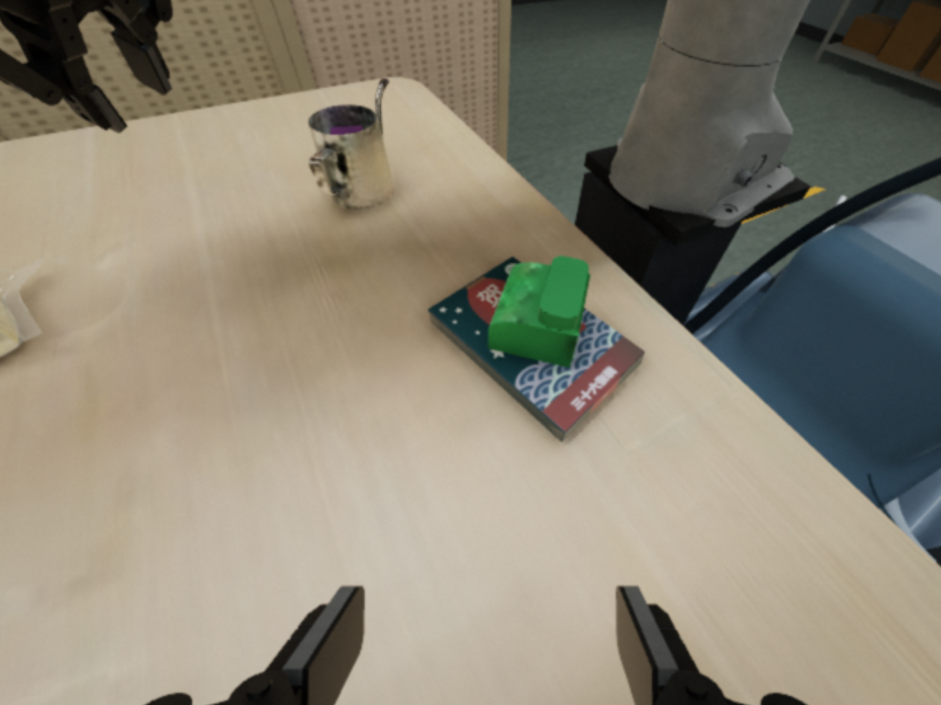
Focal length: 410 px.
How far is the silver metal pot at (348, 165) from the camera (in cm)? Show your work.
Actual span ≈ 10.5 cm
Opposite edges: (347, 104), (353, 210)
Span in pixels = √((353 - 347)² + (210 - 104)²) = 106 px
Distance = focal length · actual span / span in pixels = 410 · 10.5 / 106 = 40.6 cm
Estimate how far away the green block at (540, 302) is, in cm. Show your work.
Actual span ≈ 7.3 cm
Opposite edges: (527, 358), (549, 264)
Span in pixels = √((549 - 527)² + (358 - 264)²) = 97 px
Distance = focal length · actual span / span in pixels = 410 · 7.3 / 97 = 30.9 cm
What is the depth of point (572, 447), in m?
0.281
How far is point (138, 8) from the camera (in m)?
0.248
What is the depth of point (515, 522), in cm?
24.9
